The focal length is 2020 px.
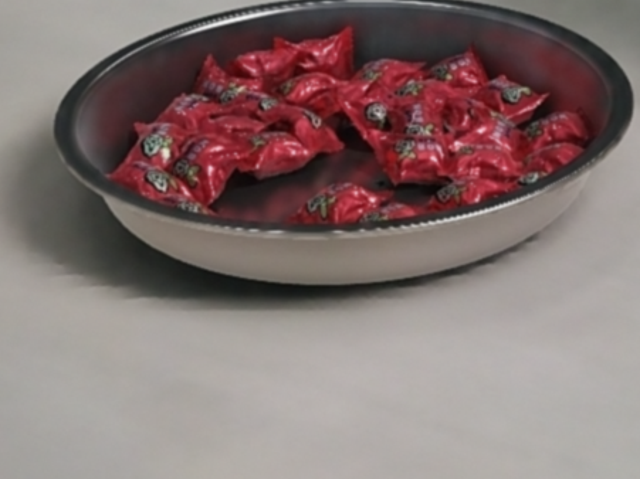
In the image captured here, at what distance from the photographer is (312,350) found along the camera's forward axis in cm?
71.5

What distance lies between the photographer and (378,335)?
2.371ft

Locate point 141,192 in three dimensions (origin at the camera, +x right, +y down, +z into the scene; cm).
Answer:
(-7.1, -1.9, 79.8)

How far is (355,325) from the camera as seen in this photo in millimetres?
730

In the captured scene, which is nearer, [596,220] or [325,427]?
[325,427]

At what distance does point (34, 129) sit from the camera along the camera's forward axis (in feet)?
2.943

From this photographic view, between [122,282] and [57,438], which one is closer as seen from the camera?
[57,438]

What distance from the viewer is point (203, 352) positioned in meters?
0.719

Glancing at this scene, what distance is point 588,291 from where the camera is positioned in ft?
2.435

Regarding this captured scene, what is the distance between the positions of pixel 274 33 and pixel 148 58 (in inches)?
2.56

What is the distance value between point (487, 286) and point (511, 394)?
75 millimetres

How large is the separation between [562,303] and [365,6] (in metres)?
0.229

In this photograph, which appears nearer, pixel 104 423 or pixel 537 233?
pixel 104 423

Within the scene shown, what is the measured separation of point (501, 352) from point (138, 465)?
0.137 meters

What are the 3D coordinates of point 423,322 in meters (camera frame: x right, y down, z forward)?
(0.037, 0.030, 0.729)

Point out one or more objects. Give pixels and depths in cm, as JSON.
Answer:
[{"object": "red candy", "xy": [410, 155], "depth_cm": 81.3}]

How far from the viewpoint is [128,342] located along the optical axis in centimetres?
72.8

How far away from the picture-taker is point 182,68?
89.3 centimetres
